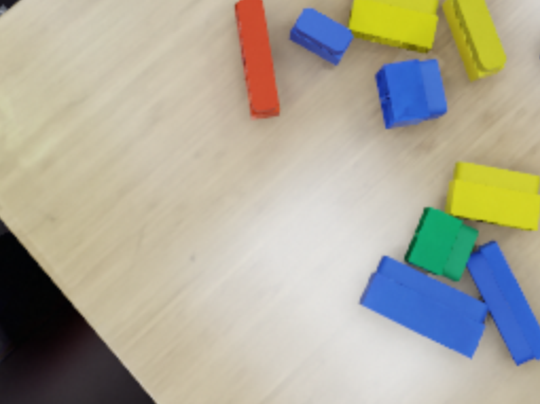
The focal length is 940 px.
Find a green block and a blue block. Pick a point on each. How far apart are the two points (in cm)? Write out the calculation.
Green block: pixel (447, 254), depth: about 98.9 cm
Blue block: pixel (416, 295), depth: about 98.1 cm
Gap across the image: about 5.3 cm
Depth gap = 98.9 - 98.1 = 0.8 cm
Straight-line distance = sqrt(gap across the image^2 + depth gap^2) = sqrt(5.3^2 + 0.8^2) = 5.4 cm
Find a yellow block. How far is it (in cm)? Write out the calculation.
Location: (500, 193)
Edges: (449, 187), (539, 204)
Size in pixels = sqrt((539 - 449)^2 + (204 - 187)^2) = 92 px
Physical size: about 9.8 cm
Depth = focal length * physical size / size in pixels = 940 * 9.8 / 92 = 100.1 cm
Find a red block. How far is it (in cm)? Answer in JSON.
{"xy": [255, 51], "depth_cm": 99.6}
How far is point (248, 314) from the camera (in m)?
1.003
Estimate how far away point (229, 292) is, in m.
1.006
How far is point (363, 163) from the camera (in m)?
1.036
